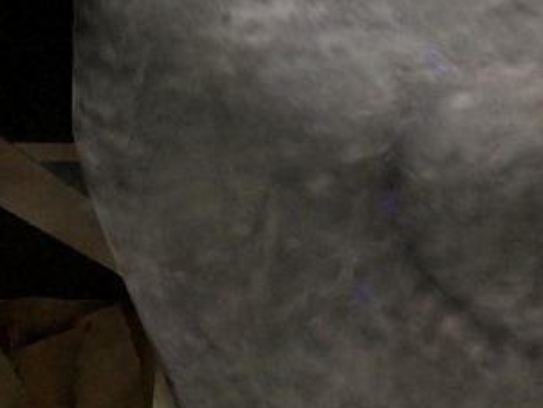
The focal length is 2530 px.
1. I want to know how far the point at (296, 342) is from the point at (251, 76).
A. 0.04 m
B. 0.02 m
A. 0.04 m
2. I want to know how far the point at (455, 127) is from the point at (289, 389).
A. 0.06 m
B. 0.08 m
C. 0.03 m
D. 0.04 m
A. 0.06 m
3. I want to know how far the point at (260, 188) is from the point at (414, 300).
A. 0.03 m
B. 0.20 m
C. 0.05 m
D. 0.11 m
A. 0.03 m
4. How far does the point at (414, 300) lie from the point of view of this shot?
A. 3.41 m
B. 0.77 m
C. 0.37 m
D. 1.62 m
C. 0.37 m
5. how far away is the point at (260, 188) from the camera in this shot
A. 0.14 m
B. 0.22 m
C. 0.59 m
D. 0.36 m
D. 0.36 m
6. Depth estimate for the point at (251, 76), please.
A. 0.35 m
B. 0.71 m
A. 0.35 m
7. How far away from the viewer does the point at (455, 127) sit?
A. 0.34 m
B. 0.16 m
A. 0.34 m
